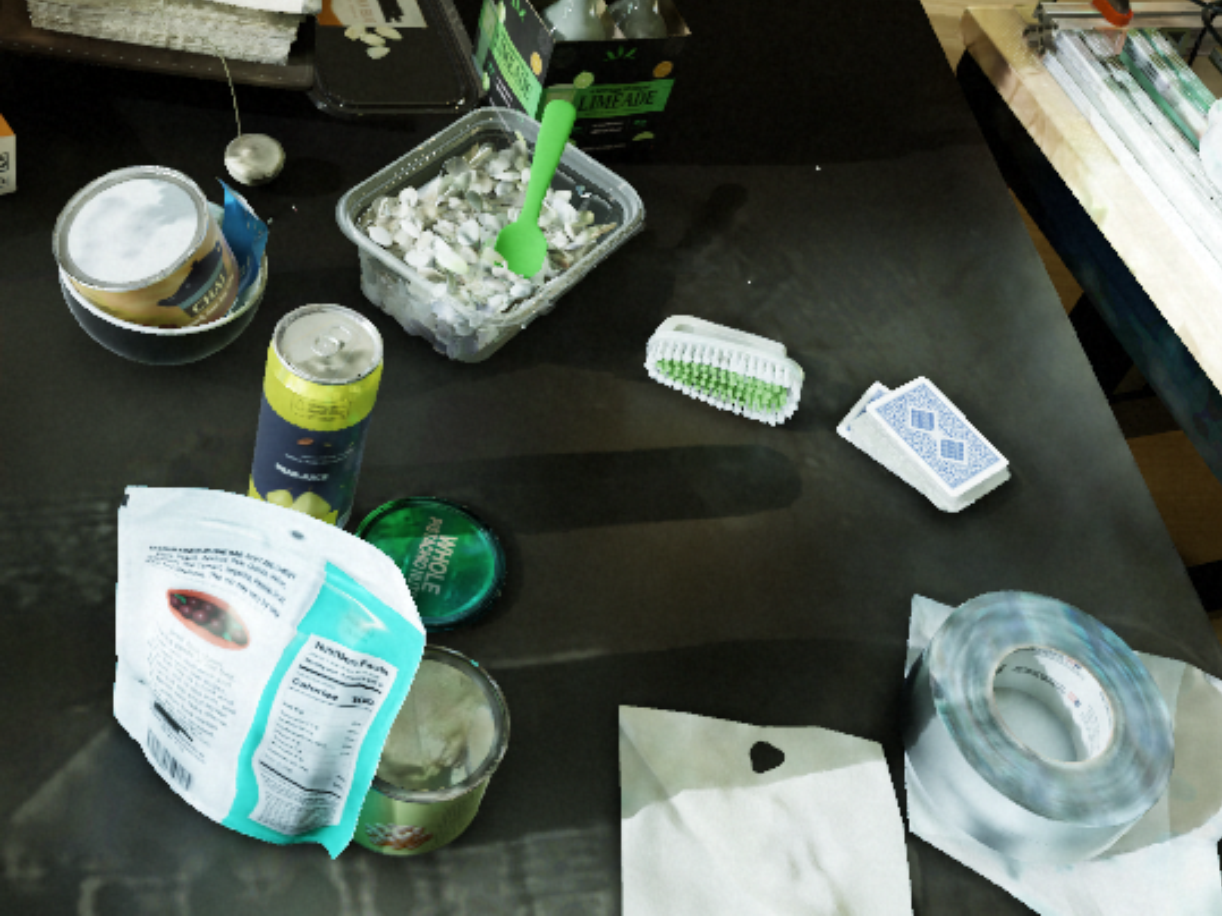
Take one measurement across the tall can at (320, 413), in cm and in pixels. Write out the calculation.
True size ≈ 5.6 cm
Edges: (261, 400), (369, 424)
Size in the image = sqrt((369 - 261)^2 + (424 - 400)^2) = 111 px
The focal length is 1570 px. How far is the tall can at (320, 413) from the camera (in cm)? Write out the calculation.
Depth = focal length * true size / size in the image = 1570 * 5.6 / 111 = 79.2 cm
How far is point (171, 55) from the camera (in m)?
1.066
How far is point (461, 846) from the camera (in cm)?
79.7
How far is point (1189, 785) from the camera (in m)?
0.950
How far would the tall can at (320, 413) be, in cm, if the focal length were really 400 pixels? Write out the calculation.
Depth = focal length * true size / size in the image = 400 * 5.6 / 111 = 20.2 cm
